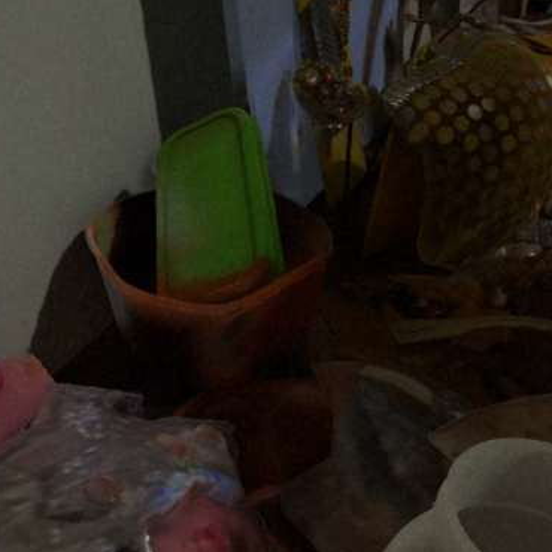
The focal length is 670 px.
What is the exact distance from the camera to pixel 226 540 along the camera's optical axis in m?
0.273

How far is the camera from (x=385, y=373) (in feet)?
1.109

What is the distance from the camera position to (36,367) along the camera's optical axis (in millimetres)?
369

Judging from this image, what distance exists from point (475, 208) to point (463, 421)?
7.53 inches

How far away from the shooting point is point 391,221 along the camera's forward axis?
1.612 feet

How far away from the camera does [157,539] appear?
0.856 feet

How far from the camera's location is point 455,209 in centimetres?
44.1

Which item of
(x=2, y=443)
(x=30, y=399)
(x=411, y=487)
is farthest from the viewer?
(x=30, y=399)

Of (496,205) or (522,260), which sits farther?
(522,260)

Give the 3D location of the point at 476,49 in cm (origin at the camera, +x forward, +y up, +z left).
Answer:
(45.6, 15.6, -13.8)

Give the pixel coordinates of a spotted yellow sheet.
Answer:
(328,15)

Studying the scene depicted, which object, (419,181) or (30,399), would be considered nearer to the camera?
(30,399)

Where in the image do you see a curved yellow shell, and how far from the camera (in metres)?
[507,139], 0.431 metres

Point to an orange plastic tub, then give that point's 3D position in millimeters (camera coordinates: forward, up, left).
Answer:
(257, 346), at (359, -38, 10)

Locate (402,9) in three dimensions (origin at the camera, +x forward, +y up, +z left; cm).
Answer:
(70.1, 28.3, -13.4)

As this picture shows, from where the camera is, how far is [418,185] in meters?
0.488

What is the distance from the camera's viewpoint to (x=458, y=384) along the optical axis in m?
0.378

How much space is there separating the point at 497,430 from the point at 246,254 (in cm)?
14.5

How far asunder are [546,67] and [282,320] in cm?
27.6

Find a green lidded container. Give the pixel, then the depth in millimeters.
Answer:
(234, 233), 357 millimeters

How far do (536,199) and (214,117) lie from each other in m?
0.233
